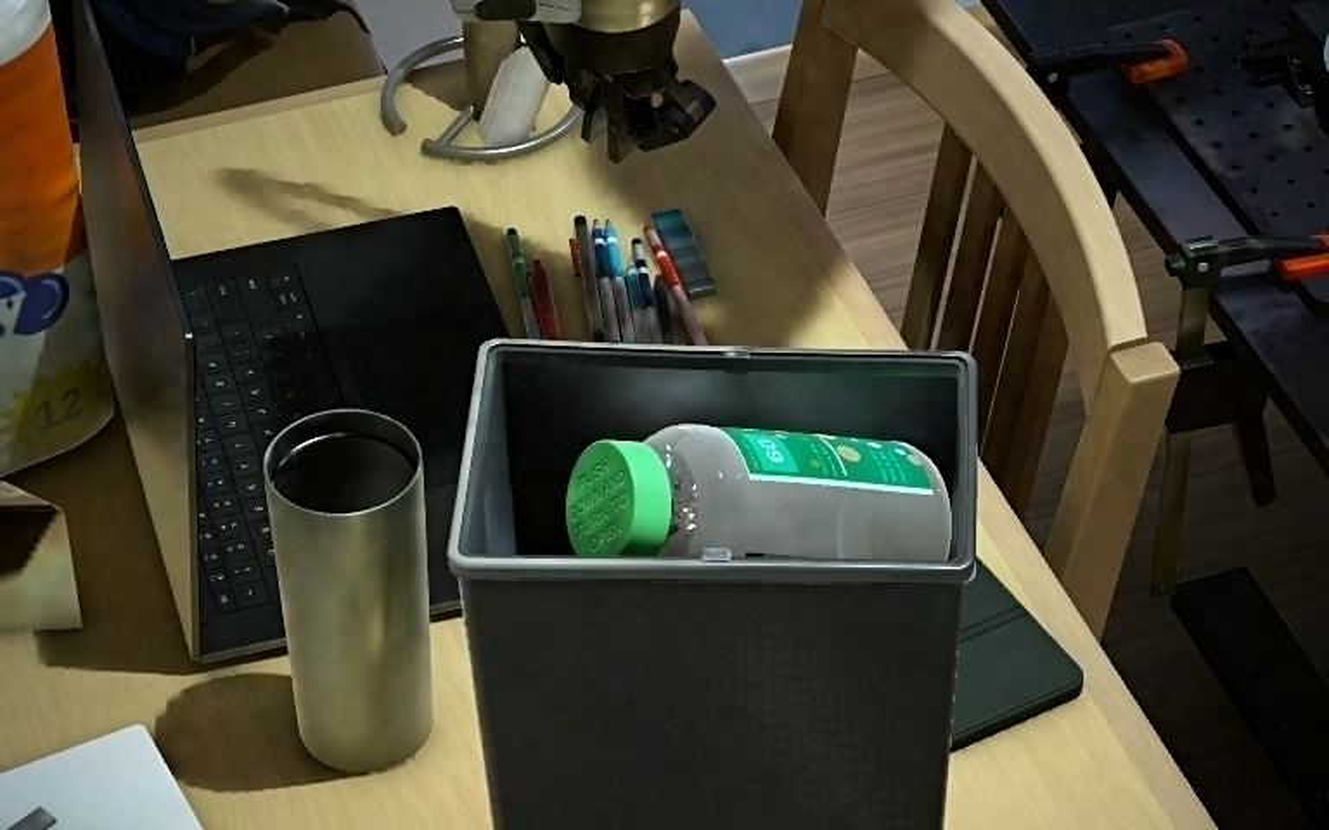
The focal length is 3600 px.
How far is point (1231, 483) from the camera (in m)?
3.165
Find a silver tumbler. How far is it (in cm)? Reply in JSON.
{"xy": [362, 597], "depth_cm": 181.1}
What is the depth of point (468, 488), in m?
1.537
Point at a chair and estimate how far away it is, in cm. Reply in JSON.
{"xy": [1047, 172], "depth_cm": 212.3}
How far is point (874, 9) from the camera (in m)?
2.276
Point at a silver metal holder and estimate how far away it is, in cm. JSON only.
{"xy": [481, 154], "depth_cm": 229.3}
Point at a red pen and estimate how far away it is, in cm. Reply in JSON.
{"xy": [542, 305], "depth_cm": 217.5}
